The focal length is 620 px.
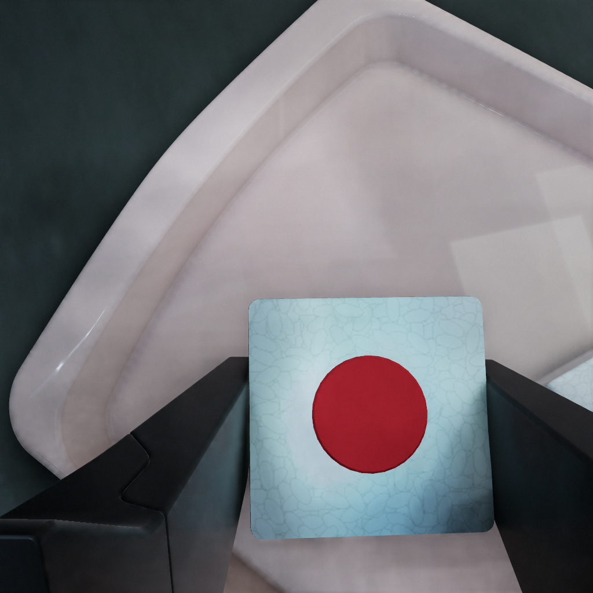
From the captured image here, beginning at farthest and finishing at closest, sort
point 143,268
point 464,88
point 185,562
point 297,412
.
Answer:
point 464,88
point 143,268
point 297,412
point 185,562

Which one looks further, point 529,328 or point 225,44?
point 225,44

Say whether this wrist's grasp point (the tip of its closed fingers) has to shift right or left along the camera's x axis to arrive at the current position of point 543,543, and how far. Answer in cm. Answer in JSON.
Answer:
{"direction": "right", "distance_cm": 2.3}

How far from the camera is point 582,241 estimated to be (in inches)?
6.04

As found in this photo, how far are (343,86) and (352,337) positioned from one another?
0.091 meters

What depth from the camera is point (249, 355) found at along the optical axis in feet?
0.319

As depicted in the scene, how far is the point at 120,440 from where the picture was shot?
0.075 metres

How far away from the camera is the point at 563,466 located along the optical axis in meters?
0.076

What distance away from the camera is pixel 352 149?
0.160 metres

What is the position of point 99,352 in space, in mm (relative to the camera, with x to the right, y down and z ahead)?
(-44, 12, 138)

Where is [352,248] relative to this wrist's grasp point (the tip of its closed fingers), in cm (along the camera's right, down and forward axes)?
(0.4, -2.8, 4.1)

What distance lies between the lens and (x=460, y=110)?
16.3 cm

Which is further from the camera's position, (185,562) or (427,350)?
(427,350)

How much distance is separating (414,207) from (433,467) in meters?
0.078

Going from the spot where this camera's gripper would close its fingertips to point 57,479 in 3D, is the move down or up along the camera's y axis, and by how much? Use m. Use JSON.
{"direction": "down", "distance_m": 0.026}

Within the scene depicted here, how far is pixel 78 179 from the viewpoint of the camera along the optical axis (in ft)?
0.527

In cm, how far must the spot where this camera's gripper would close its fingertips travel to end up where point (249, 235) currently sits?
5.6

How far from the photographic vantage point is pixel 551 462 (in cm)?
7.9

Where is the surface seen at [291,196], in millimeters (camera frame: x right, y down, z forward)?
(-1, -25, 157)

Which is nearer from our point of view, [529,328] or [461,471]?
[461,471]

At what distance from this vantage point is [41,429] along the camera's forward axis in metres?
0.130

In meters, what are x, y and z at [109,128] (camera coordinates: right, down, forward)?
(-0.050, -0.045, 0.165)

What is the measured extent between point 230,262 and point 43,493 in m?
0.094

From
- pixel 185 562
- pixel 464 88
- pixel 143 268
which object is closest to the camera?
pixel 185 562

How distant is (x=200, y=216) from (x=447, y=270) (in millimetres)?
62

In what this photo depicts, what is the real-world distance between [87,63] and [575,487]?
15.8cm
